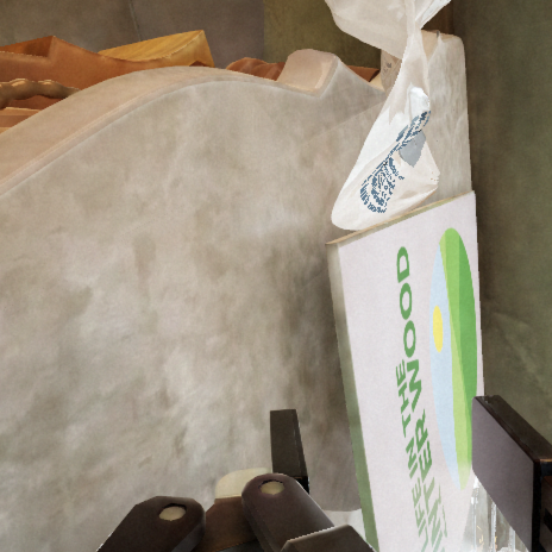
Operator: ok so the spot at pixel column 95, row 158 and the spot at pixel column 512, row 192, which one is further away from the camera in this shot
Robot: The spot at pixel column 512, row 192
Operator: What's the distance between the spot at pixel column 92, row 49 and the spot at pixel column 12, row 301?
Robot: 66.4 cm
Operator: How far is the spot at pixel column 13, row 307 from the spot at pixel column 258, row 372?
Robot: 8.7 cm
Operator: Which is more close to camera, the spot at pixel column 253, row 430 or the spot at pixel column 92, row 49?
Robot: The spot at pixel column 253, row 430
Operator: Tell me the distance from the viewpoint to the spot at pixel column 258, row 372.
Robot: 18.5 cm
Operator: Please report the distance between the lens and the spot at pixel column 13, row 307.
Robot: 11.2 cm
